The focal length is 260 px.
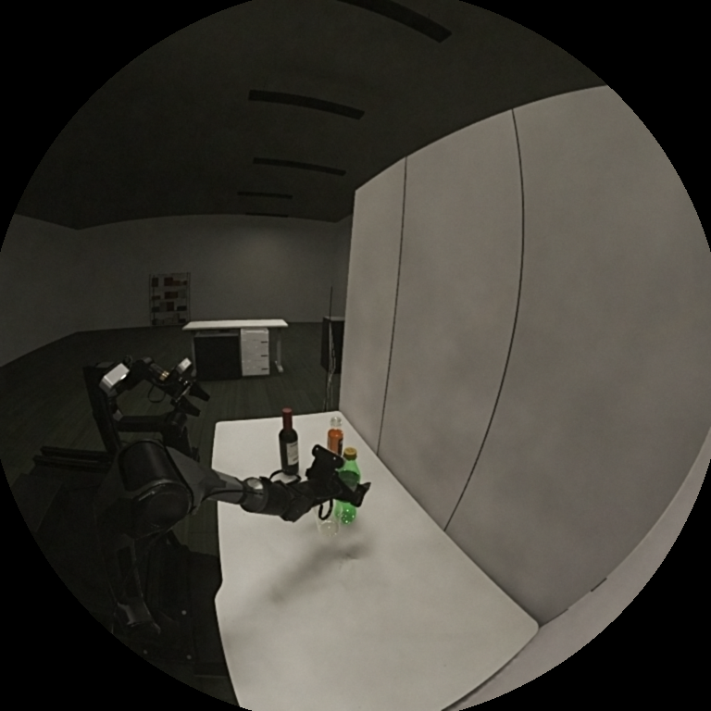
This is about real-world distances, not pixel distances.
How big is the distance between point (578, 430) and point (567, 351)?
0.130 metres

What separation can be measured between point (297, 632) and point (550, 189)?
946 mm

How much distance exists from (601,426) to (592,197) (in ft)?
1.185

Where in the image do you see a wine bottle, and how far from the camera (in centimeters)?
(290, 463), 73.9 centimeters

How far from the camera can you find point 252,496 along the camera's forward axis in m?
0.303

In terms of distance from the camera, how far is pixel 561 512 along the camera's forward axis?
287mm

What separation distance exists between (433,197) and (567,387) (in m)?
0.550

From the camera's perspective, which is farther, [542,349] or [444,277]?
[444,277]

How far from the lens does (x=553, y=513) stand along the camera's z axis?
30.2 centimetres

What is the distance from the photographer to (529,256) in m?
0.364

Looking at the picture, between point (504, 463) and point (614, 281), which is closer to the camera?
point (614, 281)

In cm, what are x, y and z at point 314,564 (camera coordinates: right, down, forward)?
(-9.6, 48.8, 45.1)

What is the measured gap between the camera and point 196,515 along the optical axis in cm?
116.4

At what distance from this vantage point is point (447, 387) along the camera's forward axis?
22.93 inches

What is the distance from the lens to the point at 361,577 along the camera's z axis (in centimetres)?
42.6

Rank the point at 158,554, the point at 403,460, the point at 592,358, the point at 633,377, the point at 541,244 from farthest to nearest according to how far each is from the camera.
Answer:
the point at 403,460 → the point at 158,554 → the point at 541,244 → the point at 592,358 → the point at 633,377

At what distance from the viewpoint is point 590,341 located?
275 mm

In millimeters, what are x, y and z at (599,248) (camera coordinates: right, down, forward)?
(374, -164, 237)
